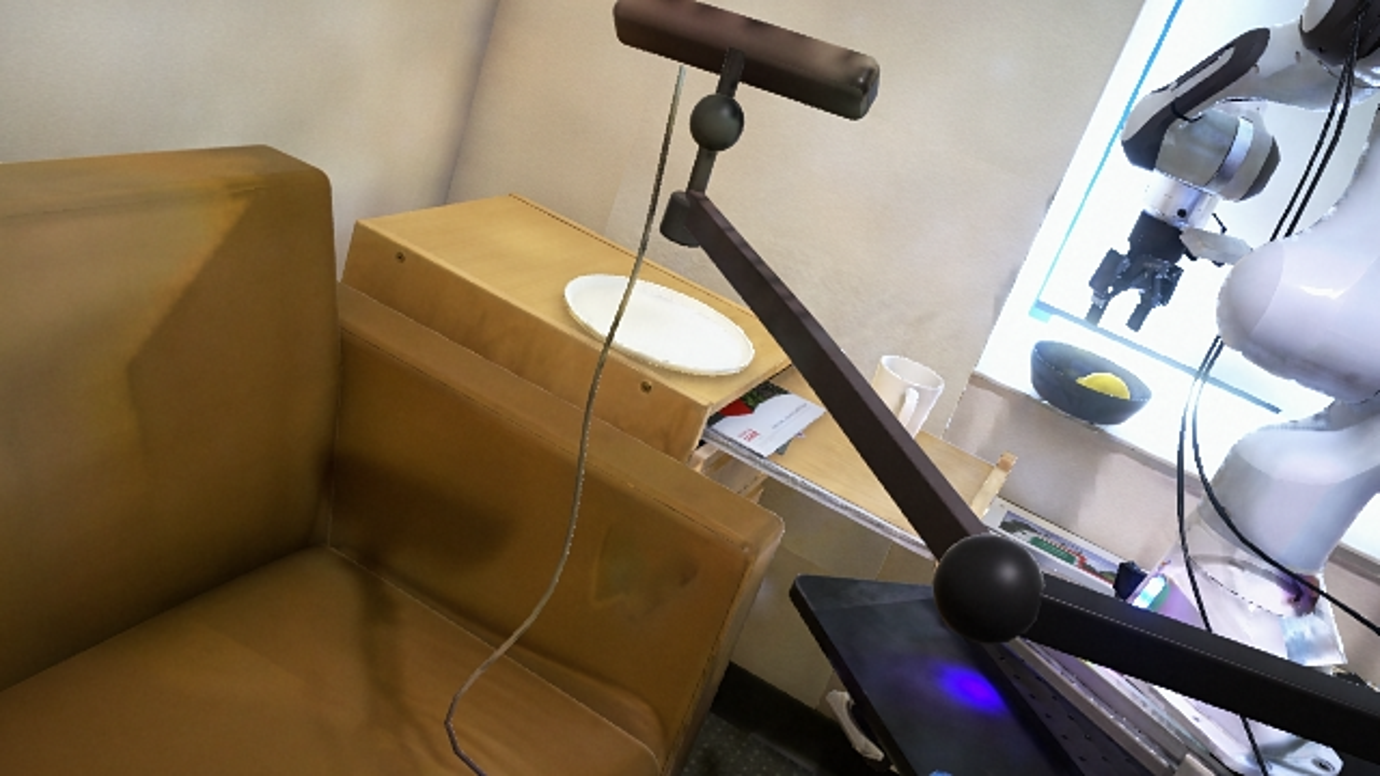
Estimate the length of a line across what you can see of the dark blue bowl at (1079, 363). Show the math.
Real size: about 16.9 cm
Edge pixels: (1028, 360), (1142, 409)
Size in the image = sqrt((1142 - 1028)^2 + (409 - 360)^2) = 124 px
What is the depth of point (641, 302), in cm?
167.7
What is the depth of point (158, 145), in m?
1.498
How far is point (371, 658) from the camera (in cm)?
129.3
